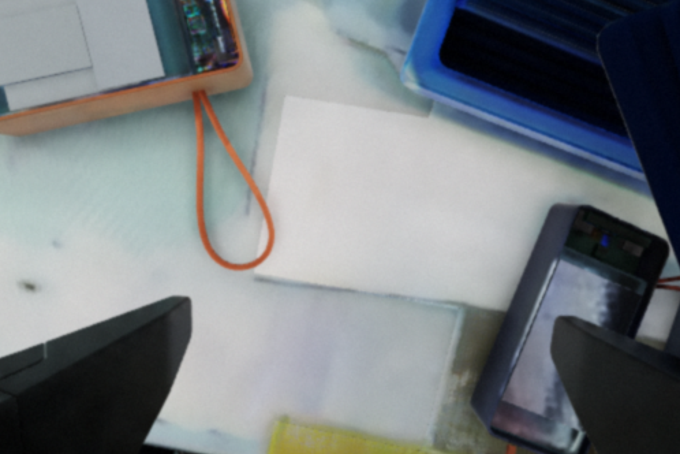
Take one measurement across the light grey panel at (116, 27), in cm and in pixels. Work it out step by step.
True span ≈ 3.4 cm
Edges: (84, 36), (151, 19)
Apparent span = √((151 − 84)² + (36 − 19)²) = 69 px
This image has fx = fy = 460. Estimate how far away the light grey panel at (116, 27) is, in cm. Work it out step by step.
Depth = focal length × true span / apparent span = 460 × 3.4 / 69 = 22.7 cm
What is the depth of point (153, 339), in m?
0.09
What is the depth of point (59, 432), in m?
0.07
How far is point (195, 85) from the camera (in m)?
0.25
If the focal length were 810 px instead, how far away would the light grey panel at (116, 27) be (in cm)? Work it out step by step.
Depth = focal length × true span / apparent span = 810 × 3.4 / 69 = 39.9 cm
